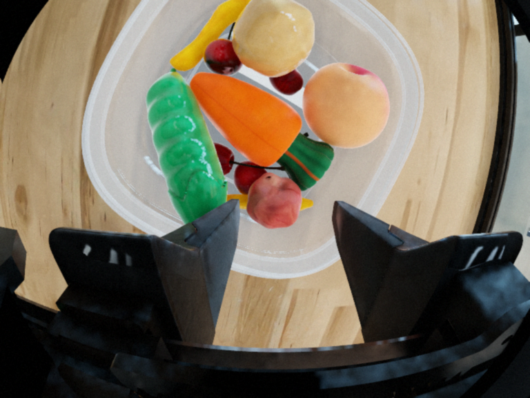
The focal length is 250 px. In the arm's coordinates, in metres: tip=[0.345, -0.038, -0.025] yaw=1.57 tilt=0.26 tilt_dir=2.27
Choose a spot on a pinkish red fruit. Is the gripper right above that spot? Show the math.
Pinkish red fruit: pixel (273, 204)
Where the gripper would land: (279, 202)
Offset right in the picture ≈ -0.003 m
Offset up in the picture ≈ -0.001 m
Picture right, in the arm's axes = (cos(yaw), sin(yaw)) = (cos(1.57), sin(1.57)) = (0.001, 1.000)
Picture up, in the arm's axes = (-sin(yaw), cos(yaw)) = (-1.000, 0.001)
Move = offset right × picture right + offset up × picture up = -0.003 × (0.001, 1.000) + (-0.001) × (-1.000, 0.001) = (0.001, -0.003) m
Target = tip + move = (0.345, -0.038) + (0.001, -0.003) = (0.346, -0.041) m
Length of the move = √(0.001² + (-0.003)²) = 0.003 m
Lined up (within 0.02 m)? 0.003 < 0.02, so yes
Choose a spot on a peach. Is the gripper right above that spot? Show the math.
Peach: pixel (361, 116)
Where the gripper would land: (279, 202)
Offset right in the picture ≈ 0.041 m
Offset up in the picture ≈ 0.046 m
Picture right, in the arm's axes = (cos(yaw), sin(yaw)) = (cos(1.57), sin(1.57)) = (0.001, 1.000)
Picture up, in the arm's axes = (-sin(yaw), cos(yaw)) = (-1.000, 0.001)
Move = offset right × picture right + offset up × picture up = 0.041 × (0.001, 1.000) + 0.046 × (-1.000, 0.001) = (-0.046, 0.041) m
Target = tip + move = (0.345, -0.038) + (-0.046, 0.041) = (0.299, 0.003) m
Length of the move = √((-0.046)² + 0.041²) = 0.062 m
Lined up (within 0.02 m)? 0.062 ≥ 0.02, so no
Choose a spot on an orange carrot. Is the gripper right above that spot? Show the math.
Orange carrot: pixel (251, 128)
Where the gripper would land: (279, 202)
Offset right in the picture ≈ -0.014 m
Offset up in the picture ≈ 0.037 m
Picture right, in the arm's axes = (cos(yaw), sin(yaw)) = (cos(1.57), sin(1.57)) = (0.001, 1.000)
Picture up, in the arm's axes = (-sin(yaw), cos(yaw)) = (-1.000, 0.001)
Move = offset right × picture right + offset up × picture up = -0.014 × (0.001, 1.000) + 0.037 × (-1.000, 0.001) = (-0.037, -0.014) m
Target = tip + move = (0.345, -0.038) + (-0.037, -0.014) = (0.308, -0.052) m
Length of the move = √((-0.037)² + (-0.014)²) = 0.040 m
Lined up (within 0.02 m)? 0.040 ≥ 0.02, so no
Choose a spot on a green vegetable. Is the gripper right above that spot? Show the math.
Green vegetable: pixel (176, 141)
Where the gripper would land: (279, 202)
Offset right in the picture ≈ -0.050 m
Offset up in the picture ≈ 0.031 m
Picture right, in the arm's axes = (cos(yaw), sin(yaw)) = (cos(1.57), sin(1.57)) = (0.001, 1.000)
Picture up, in the arm's axes = (-sin(yaw), cos(yaw)) = (-1.000, 0.001)
Move = offset right × picture right + offset up × picture up = -0.050 × (0.001, 1.000) + 0.031 × (-1.000, 0.001) = (-0.031, -0.050) m
Target = tip + move = (0.345, -0.038) + (-0.031, -0.050) = (0.314, -0.088) m
Length of the move = √((-0.031)² + (-0.050)²) = 0.059 m
Lined up (within 0.02 m)? 0.059 ≥ 0.02, so no
